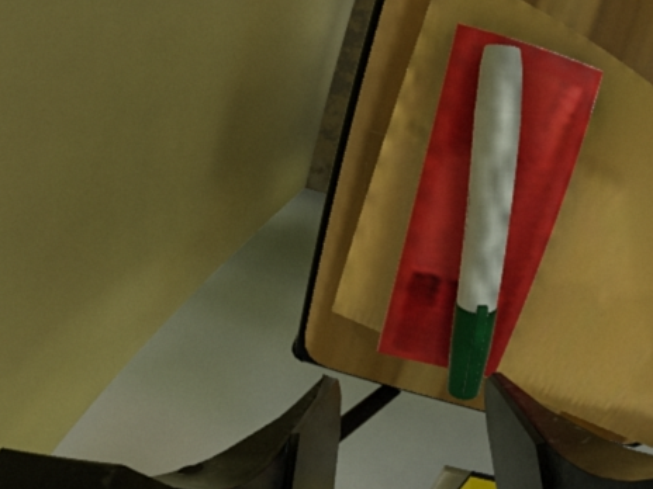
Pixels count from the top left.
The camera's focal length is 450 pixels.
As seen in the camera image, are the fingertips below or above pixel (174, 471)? above
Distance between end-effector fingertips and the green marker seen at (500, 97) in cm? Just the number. 9.4
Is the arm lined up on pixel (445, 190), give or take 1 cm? no
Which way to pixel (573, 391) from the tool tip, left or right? right
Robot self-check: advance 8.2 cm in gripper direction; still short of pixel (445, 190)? no
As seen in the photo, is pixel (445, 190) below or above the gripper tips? above
